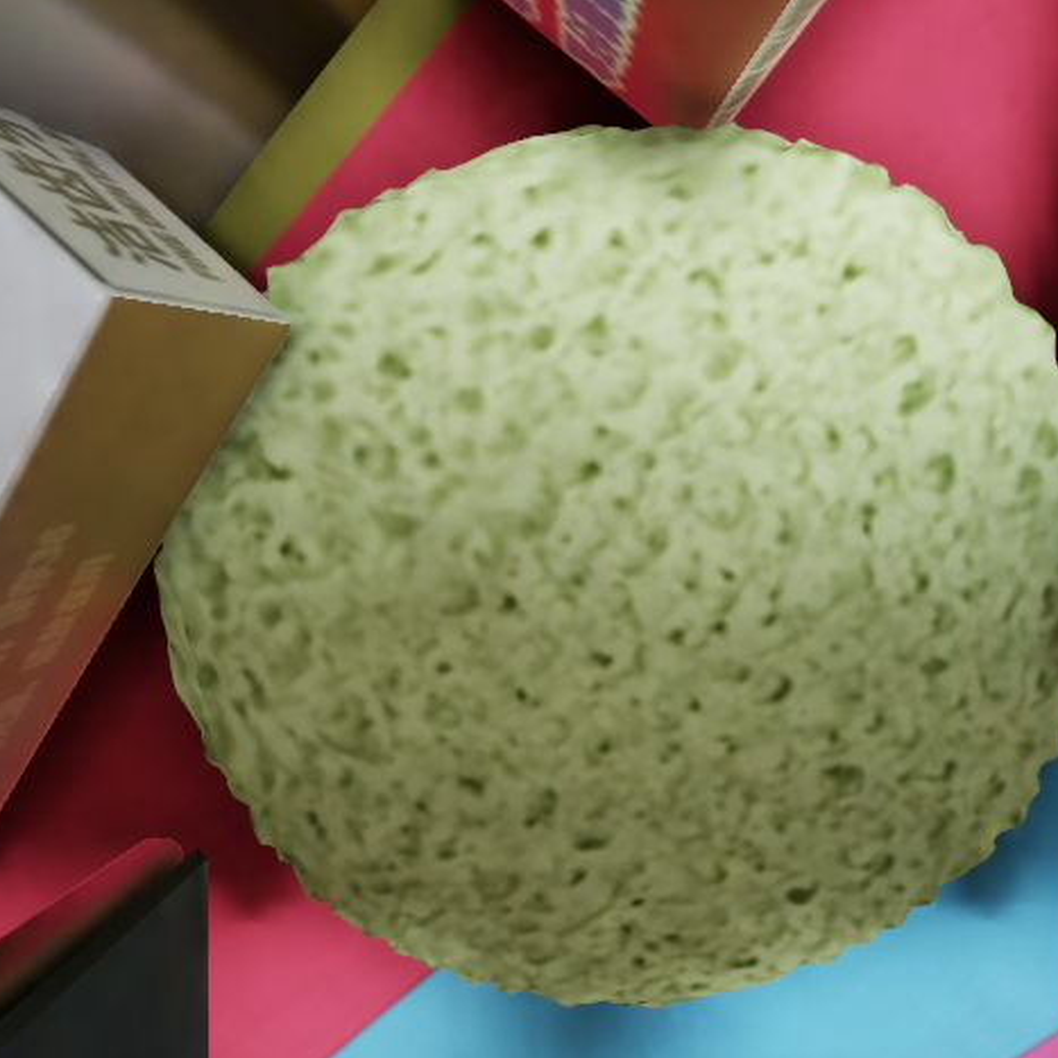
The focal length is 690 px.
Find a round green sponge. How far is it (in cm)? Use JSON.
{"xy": [653, 422], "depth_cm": 5.3}
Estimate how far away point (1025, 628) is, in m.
0.058
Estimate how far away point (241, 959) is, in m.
0.084
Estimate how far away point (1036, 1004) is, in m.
0.087
